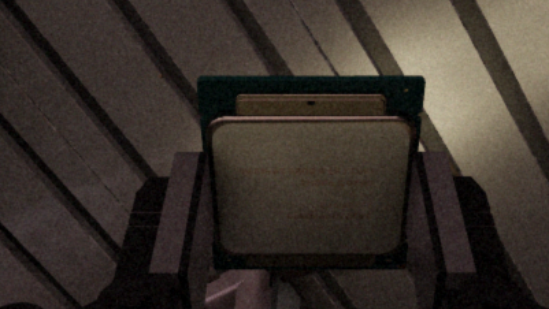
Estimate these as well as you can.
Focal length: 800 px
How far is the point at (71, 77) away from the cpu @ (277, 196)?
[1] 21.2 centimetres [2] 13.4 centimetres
1
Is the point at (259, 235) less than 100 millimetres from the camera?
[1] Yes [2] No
2
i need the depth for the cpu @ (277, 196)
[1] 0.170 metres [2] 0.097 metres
1
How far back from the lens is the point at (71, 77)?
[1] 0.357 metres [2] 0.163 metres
1
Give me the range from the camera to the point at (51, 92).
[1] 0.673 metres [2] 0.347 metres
2
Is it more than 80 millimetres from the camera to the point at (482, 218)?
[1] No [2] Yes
2
